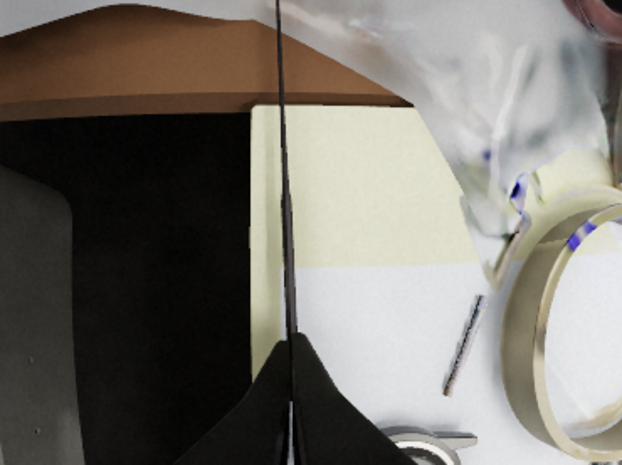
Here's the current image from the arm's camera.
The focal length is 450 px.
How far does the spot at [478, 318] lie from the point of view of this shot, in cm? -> Approximately 12.8 cm.
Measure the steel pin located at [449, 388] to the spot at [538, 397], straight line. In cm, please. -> Approximately 2.7 cm.
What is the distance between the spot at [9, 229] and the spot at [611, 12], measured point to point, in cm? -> Approximately 47.0 cm.
